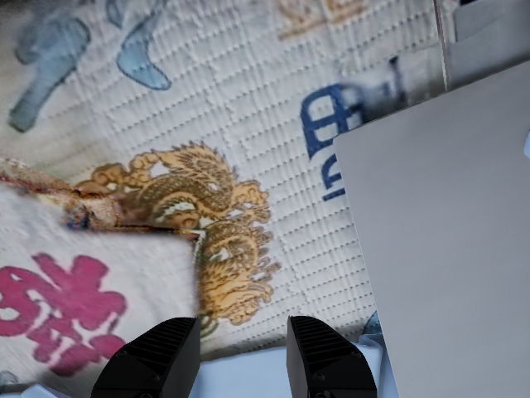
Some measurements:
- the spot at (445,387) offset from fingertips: right: 6.1 inches; down: 4.2 inches; forward: 5.0 inches
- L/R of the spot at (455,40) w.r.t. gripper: right
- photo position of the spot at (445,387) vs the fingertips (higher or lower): lower
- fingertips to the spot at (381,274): right: 3.5 inches; up: 0.1 inches; forward: 3.4 inches
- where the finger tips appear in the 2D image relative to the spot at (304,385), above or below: above
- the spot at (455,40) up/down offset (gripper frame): up: 5.6 inches
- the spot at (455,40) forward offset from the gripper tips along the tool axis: 1.7 inches
